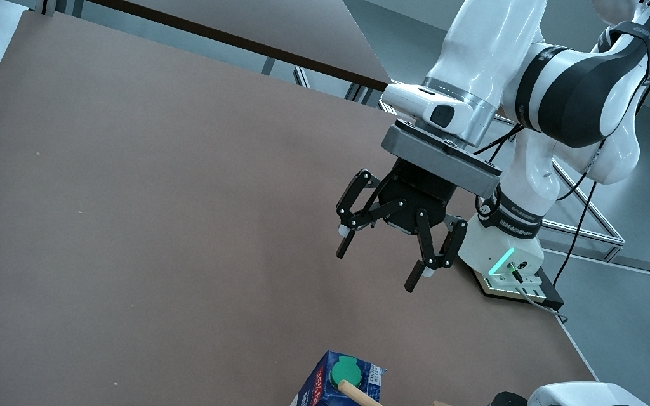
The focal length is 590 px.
the wooden cup rack at (x=355, y=393) distance from lens: 436 millimetres
point (x=313, y=250) distance from lens: 1130 millimetres
point (x=44, y=172) distance from lens: 998 millimetres
point (x=558, y=390) distance from lens: 308 millimetres
point (x=532, y=365) distance from lens: 1128 millimetres
point (x=490, y=349) distance from lens: 1114 millimetres
depth to point (x=285, y=370): 876 millimetres
